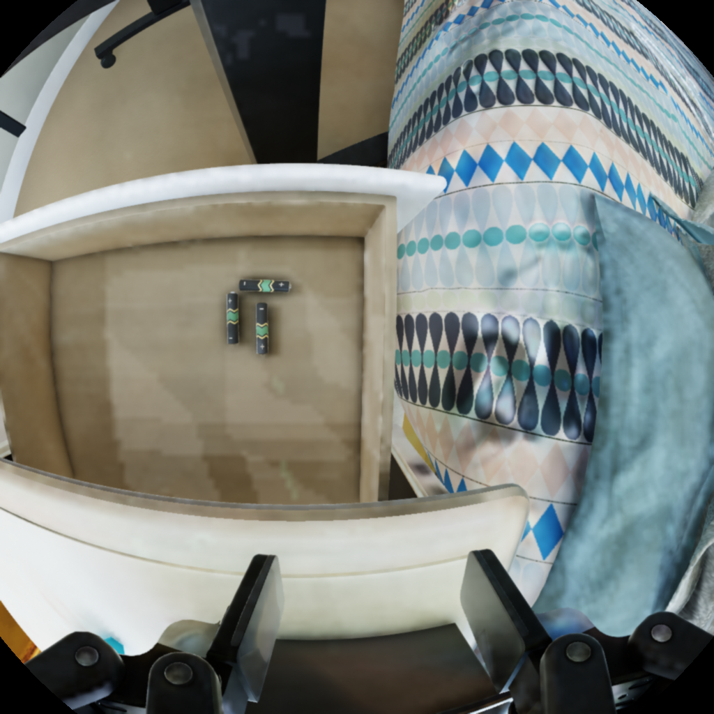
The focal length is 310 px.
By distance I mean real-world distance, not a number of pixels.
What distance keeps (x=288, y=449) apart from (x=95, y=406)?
0.693 feet

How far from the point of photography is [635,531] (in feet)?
0.333

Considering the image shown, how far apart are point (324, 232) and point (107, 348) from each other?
235 mm

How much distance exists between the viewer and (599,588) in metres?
0.102

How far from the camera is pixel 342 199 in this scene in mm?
173

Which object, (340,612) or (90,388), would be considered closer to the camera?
(340,612)

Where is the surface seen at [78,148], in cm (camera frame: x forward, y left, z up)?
(58.6, 95.4, 71.5)

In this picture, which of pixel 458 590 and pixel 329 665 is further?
pixel 458 590

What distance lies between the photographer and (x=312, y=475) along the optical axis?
278mm

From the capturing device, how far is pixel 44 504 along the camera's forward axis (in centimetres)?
9.4

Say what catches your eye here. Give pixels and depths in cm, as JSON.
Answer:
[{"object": "blue cloth", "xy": [667, 210], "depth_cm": 16.9}, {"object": "small battery", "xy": [263, 283], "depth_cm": 24.2}]

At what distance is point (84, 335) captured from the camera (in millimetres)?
229

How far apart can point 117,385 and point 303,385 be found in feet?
0.619

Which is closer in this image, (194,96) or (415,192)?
(415,192)

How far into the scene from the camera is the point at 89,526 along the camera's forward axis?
0.324 ft

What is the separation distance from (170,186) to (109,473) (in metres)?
0.297

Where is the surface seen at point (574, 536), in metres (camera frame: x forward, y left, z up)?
(0.136, -0.132, -0.109)

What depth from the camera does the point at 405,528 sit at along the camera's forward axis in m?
0.122
